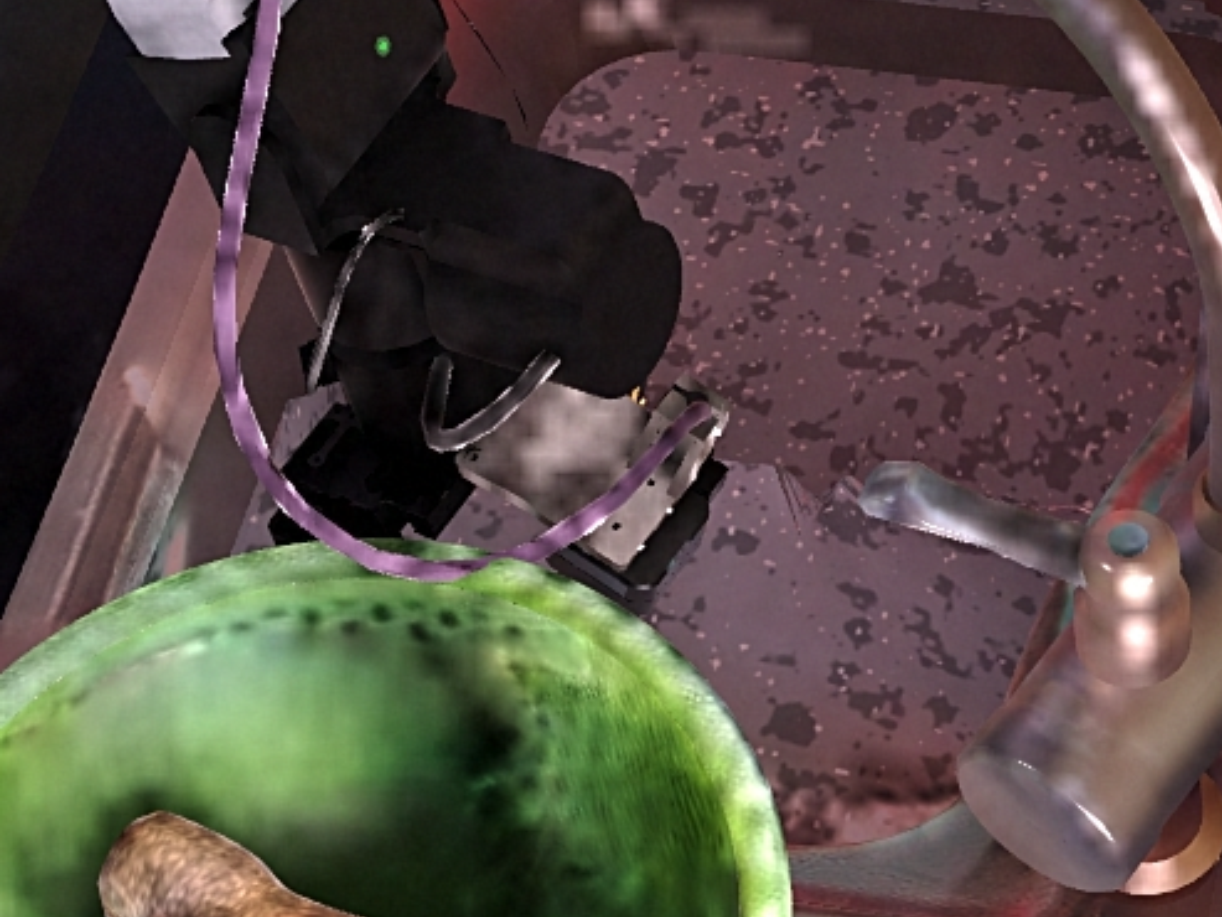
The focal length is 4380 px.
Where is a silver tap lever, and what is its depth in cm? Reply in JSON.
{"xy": [950, 504], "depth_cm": 125.0}
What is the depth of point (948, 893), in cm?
135.5
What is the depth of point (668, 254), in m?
1.36
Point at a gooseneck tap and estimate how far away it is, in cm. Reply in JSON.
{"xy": [1076, 757], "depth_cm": 125.8}
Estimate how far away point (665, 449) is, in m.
1.35
